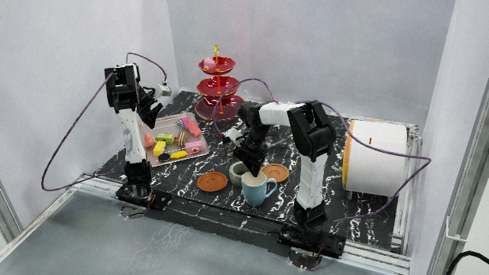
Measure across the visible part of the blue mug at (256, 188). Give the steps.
Real span ≈ 11.9 cm
Opposite edges: (242, 188), (276, 188)
Span in the image = 276 - 242 = 34 px
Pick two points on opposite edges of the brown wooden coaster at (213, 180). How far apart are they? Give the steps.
Real span ≈ 11.2 cm
Opposite edges: (197, 182), (227, 182)
Span in the image = 227 - 197 = 30 px
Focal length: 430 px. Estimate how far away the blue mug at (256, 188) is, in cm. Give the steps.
Distance = focal length * real span / span in the image = 430 * 11.9 / 34 = 150.5 cm
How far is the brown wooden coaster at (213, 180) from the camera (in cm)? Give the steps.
Distance = focal length * real span / span in the image = 430 * 11.2 / 30 = 160.5 cm
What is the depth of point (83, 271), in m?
1.292
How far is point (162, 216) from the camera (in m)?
1.466
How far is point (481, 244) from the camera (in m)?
2.260
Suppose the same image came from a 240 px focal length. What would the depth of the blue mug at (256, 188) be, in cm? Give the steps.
Distance = focal length * real span / span in the image = 240 * 11.9 / 34 = 84.0 cm
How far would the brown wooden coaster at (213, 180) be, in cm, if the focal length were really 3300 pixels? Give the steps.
Distance = focal length * real span / span in the image = 3300 * 11.2 / 30 = 1232.0 cm
